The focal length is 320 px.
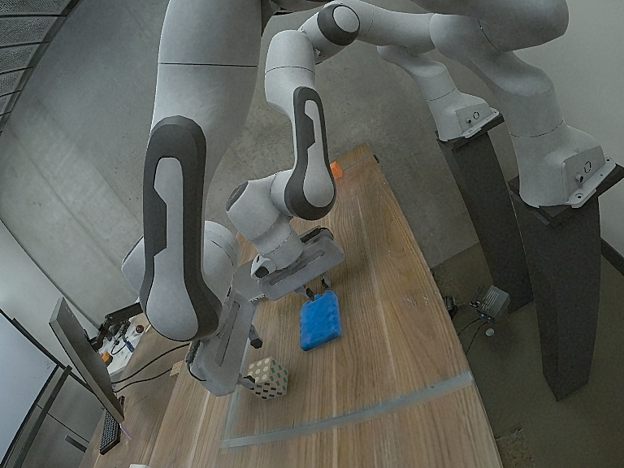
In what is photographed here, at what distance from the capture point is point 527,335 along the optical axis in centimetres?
111.4

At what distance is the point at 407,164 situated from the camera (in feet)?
5.001

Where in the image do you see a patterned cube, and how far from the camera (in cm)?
(264, 388), 53.5 cm

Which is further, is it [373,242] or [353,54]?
[353,54]

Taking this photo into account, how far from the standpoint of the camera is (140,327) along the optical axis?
5.281 ft

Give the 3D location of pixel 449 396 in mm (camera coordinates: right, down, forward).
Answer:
(185, 219, 366)

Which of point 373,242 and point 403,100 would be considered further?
point 403,100

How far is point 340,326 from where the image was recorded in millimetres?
603

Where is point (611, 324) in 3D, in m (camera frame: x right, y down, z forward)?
(1.209, 0.366, 0.857)

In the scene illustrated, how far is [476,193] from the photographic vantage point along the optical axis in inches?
38.43

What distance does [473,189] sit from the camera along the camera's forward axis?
3.181 ft

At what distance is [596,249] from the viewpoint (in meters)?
0.496

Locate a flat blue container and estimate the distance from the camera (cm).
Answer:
[322, 330], 60.0 cm

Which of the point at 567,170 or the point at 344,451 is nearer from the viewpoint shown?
the point at 344,451

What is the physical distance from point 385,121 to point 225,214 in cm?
96.3

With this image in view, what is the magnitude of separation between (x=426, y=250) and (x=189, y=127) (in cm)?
171.1

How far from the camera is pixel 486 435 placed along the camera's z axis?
0.957 feet

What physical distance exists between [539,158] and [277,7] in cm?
46.6

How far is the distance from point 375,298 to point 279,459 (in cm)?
35.1
